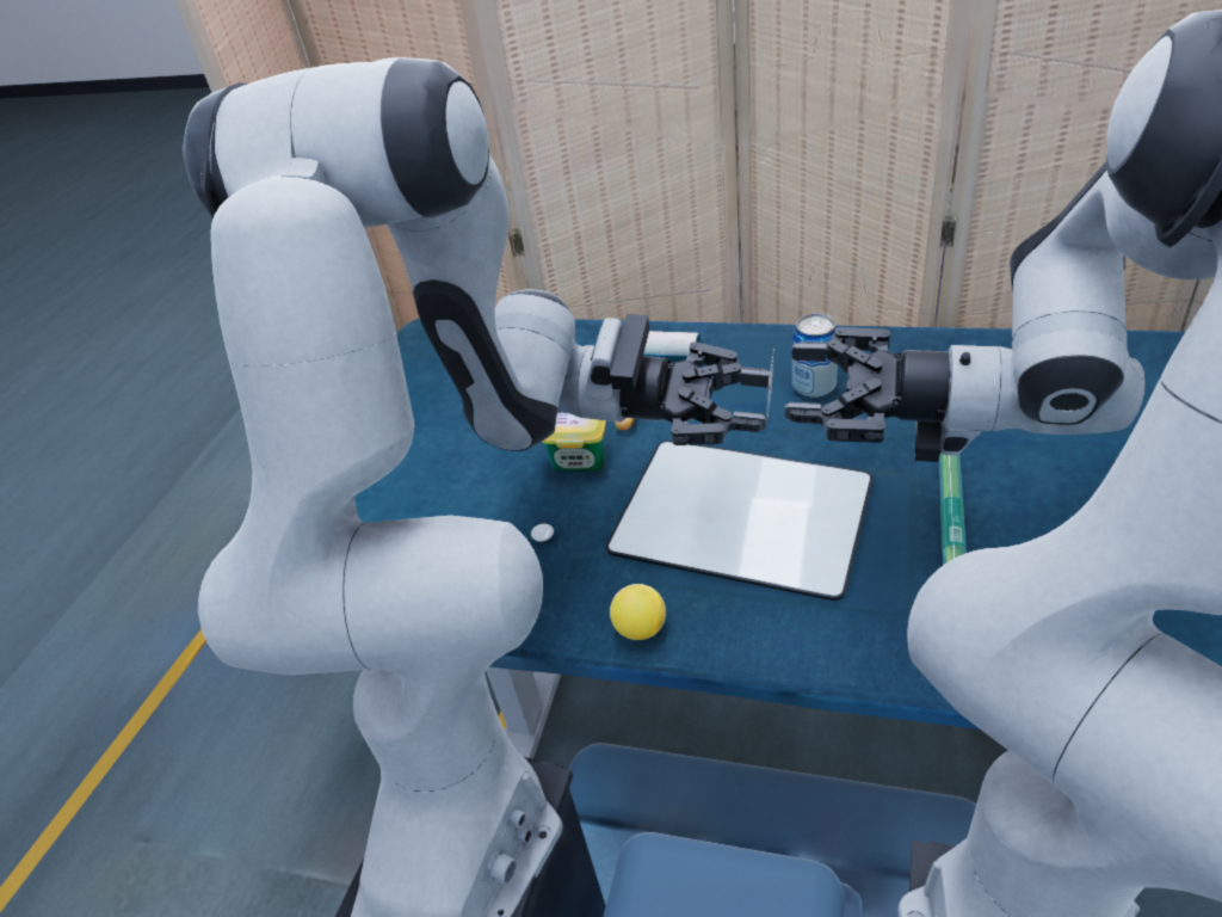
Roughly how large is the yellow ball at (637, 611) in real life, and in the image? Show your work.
Real size ≈ 6.2 cm
Edge pixels: (637, 584), (637, 639)
Size in the image = 639 - 584 = 55 px
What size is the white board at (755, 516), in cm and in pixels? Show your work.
Real size ≈ 30.0 cm
Edge pixels: (633, 491), (858, 537)
Size in the image = √((858 - 633)² + (537 - 491)²) = 230 px
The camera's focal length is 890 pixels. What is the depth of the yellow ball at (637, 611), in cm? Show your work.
Distance = focal length × real size / size in the image = 890 × 6.2 / 55 = 100.3 cm
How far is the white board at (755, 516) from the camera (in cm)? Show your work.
Distance = focal length × real size / size in the image = 890 × 30.0 / 230 = 116.1 cm
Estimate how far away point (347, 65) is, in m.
0.60
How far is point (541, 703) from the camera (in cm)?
184.1
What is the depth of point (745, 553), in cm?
110.0
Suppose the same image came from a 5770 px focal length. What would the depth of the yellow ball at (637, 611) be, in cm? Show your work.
Distance = focal length × real size / size in the image = 5770 × 6.2 / 55 = 650.4 cm
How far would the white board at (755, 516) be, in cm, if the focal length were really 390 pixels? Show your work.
Distance = focal length × real size / size in the image = 390 × 30.0 / 230 = 50.9 cm
